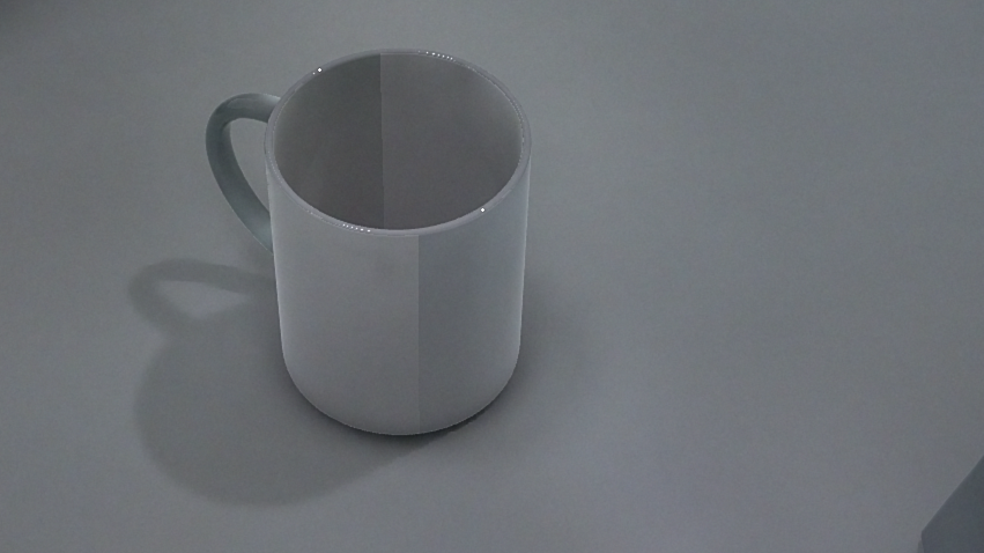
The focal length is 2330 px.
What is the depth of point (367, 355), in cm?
71.7
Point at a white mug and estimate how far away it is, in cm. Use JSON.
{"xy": [372, 264], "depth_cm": 68.6}
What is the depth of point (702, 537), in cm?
71.7
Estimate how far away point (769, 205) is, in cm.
81.6
